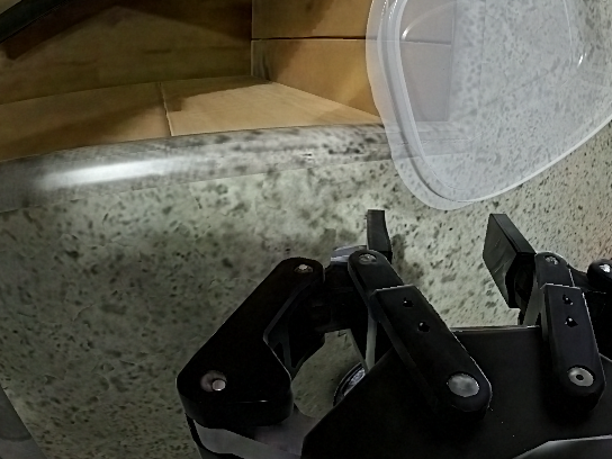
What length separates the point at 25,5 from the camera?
68.9cm

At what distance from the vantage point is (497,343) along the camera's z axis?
0.088m

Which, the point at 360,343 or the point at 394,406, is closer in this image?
the point at 394,406

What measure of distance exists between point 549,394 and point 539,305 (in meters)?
0.034

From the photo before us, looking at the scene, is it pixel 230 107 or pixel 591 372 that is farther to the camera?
pixel 230 107

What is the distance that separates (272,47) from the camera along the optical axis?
29.17 inches

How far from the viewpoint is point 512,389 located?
0.075 meters

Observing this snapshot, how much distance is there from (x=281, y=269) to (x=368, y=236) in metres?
0.036

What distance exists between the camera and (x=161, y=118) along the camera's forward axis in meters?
0.430

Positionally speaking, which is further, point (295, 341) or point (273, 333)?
point (295, 341)

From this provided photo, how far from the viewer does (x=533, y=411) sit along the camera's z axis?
0.069 m

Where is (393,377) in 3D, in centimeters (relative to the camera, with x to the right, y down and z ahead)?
(1.7, 3.1, 8.3)

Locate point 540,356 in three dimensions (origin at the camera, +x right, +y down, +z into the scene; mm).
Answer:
(52, 29, 82)

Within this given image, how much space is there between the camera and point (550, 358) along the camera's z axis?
0.075 meters

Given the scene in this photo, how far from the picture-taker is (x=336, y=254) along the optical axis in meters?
0.133

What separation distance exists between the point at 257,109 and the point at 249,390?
424 millimetres

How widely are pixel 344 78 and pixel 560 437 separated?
0.480 metres
